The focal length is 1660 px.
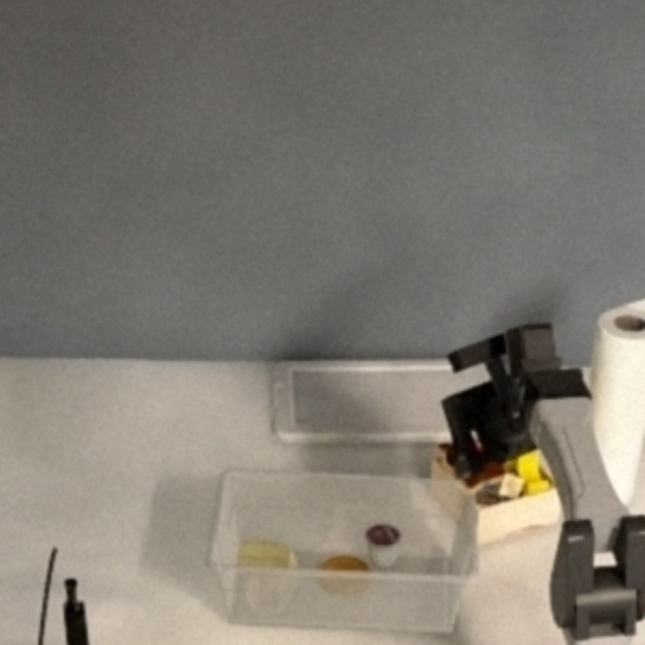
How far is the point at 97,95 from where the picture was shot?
7.773 ft

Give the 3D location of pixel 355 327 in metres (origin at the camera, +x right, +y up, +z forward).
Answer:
(0.051, -0.008, 2.575)

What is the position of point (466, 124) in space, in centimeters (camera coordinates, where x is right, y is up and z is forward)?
(20.6, 28.1, 239.5)

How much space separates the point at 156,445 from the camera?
2417 mm

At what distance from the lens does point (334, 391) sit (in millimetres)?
2526

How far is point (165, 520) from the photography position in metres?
2.272

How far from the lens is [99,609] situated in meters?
2.115

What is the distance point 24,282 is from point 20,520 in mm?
420

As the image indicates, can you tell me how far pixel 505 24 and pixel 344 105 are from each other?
251 millimetres

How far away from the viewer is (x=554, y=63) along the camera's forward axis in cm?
234.6

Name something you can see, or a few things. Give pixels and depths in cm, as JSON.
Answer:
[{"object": "clear plastic bin", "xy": [441, 509], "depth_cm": 218.6}]

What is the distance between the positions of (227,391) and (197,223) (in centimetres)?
26.0

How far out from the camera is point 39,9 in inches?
90.70

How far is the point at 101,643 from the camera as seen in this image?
2062 millimetres
